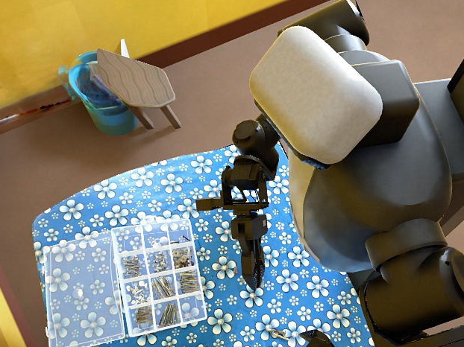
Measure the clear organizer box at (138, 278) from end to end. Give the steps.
Real size ~ 36.6 cm
Edge pixels: (46, 300), (198, 264)
Size in the image = sqrt((198 - 46)**2 + (300 - 264)**2) = 156 px
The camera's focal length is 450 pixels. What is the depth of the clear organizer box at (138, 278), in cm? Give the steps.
Distance = focal length * real size / size in the image = 450 * 36.6 / 156 = 105.6 cm
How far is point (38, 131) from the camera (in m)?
2.099
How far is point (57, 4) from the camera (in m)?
1.745
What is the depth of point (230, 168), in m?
1.034
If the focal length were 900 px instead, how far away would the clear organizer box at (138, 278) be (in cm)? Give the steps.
Distance = focal length * real size / size in the image = 900 * 36.6 / 156 = 211.2 cm
